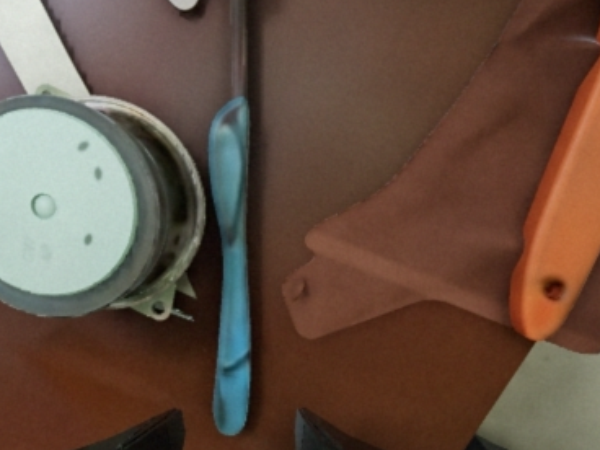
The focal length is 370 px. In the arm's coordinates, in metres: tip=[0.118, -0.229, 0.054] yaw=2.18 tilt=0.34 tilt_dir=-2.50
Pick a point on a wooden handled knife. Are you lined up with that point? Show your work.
Wooden handled knife: pixel (36, 51)
Going straight down, the gripper lands at: (244, 357)
Offset right in the image ~ -0.072 m
Offset up in the image ~ 0.110 m
Image right, in the arm's axes = (cos(yaw), sin(yaw)) = (cos(2.18), sin(2.18)) = (-0.572, 0.820)
Image up, in the arm's axes = (-sin(yaw), cos(yaw)) = (-0.820, -0.572)
Move = offset right * image right + offset up * image up = -0.072 * (-0.572, 0.820) + 0.110 * (-0.820, -0.572) = (-0.049, -0.122) m
Target = tip + move = (0.118, -0.229) + (-0.049, -0.122) = (0.069, -0.351) m
Distance to move = sqrt((-0.049)**2 + (-0.122)**2) = 0.131 m
Lined up (within 0.02 m)? 0.131 >= 0.02, so no
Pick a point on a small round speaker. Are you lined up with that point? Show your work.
Small round speaker: pixel (118, 183)
Going straight down, the gripper lands at: (244, 357)
Offset right in the image ~ -0.031 m
Offset up in the image ~ 0.063 m
Image right, in the arm's axes = (cos(yaw), sin(yaw)) = (cos(2.18), sin(2.18)) = (-0.572, 0.820)
Image up, in the arm's axes = (-sin(yaw), cos(yaw)) = (-0.820, -0.572)
Move = offset right * image right + offset up * image up = -0.031 * (-0.572, 0.820) + 0.063 * (-0.820, -0.572) = (-0.034, -0.061) m
Target = tip + move = (0.118, -0.229) + (-0.034, -0.061) = (0.084, -0.290) m
Distance to move = sqrt((-0.034)**2 + (-0.061)**2) = 0.070 m
Lined up (within 0.02 m)? 0.070 >= 0.02, so no
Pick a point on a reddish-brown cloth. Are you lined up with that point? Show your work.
Reddish-brown cloth: pixel (445, 243)
Going straight down, the gripper lands at: (244, 357)
Offset right in the image ~ 0.076 m
Offset up in the image ~ 0.044 m
Image right, in the arm's axes = (cos(yaw), sin(yaw)) = (cos(2.18), sin(2.18)) = (-0.572, 0.820)
Image up, in the arm's axes = (-sin(yaw), cos(yaw)) = (-0.820, -0.572)
Move = offset right * image right + offset up * image up = 0.076 * (-0.572, 0.820) + 0.044 * (-0.820, -0.572) = (-0.080, 0.037) m
Target = tip + move = (0.118, -0.229) + (-0.080, 0.037) = (0.038, -0.192) m
Distance to move = sqrt((-0.080)**2 + 0.037**2) = 0.088 m
Lined up (within 0.02 m)? 0.088 >= 0.02, so no
